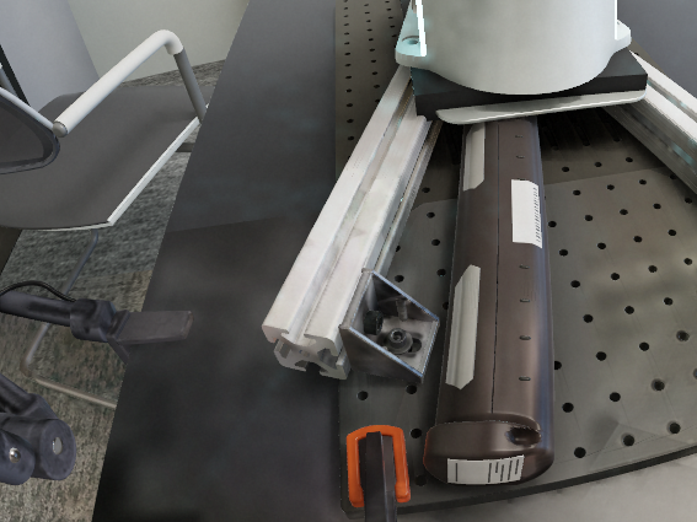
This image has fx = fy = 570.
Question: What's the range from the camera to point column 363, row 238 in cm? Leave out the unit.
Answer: 31.0

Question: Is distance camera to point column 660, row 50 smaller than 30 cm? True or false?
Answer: false

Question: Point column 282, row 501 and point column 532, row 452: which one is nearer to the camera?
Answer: point column 532, row 452

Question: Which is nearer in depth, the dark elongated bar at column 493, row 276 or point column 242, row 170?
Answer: dark elongated bar at column 493, row 276

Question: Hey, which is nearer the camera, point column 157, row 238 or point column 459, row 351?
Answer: point column 459, row 351

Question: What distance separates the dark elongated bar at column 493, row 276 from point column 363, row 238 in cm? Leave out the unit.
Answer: 7.5

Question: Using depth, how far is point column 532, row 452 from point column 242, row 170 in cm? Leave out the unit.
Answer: 33.4

